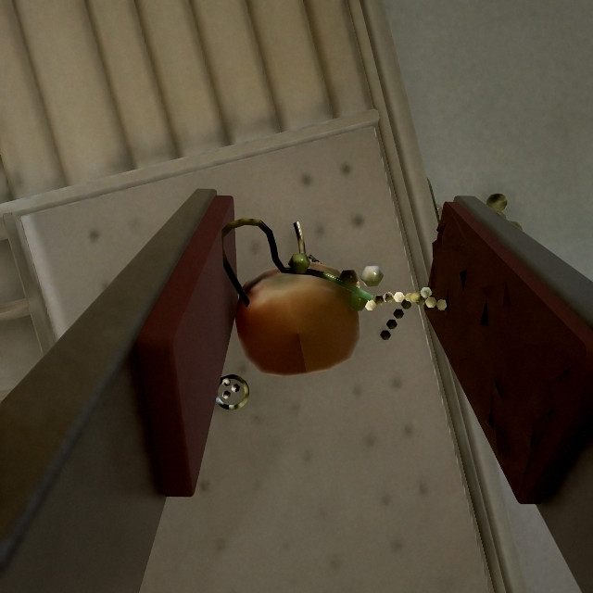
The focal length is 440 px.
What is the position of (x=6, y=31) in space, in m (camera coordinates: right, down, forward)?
(-0.076, -0.070, 0.116)

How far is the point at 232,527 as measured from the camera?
12.1cm

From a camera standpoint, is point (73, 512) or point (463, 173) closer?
point (73, 512)

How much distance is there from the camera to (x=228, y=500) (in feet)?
0.397

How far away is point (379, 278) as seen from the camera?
66 millimetres

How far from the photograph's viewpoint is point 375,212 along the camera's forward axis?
11.9cm

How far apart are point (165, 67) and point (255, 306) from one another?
0.276 feet

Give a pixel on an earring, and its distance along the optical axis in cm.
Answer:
(224, 382), 11.5 cm

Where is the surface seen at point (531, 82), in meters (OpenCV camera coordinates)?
(0.089, -0.081, 0.167)

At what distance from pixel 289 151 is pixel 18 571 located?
0.361 feet

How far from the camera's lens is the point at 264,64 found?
0.394ft

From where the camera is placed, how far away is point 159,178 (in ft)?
0.384

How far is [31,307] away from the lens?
117 millimetres

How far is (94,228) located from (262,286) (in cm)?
7.0

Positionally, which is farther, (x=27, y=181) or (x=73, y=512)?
(x=27, y=181)

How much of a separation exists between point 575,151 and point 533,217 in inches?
1.17

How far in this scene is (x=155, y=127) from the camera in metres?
0.118
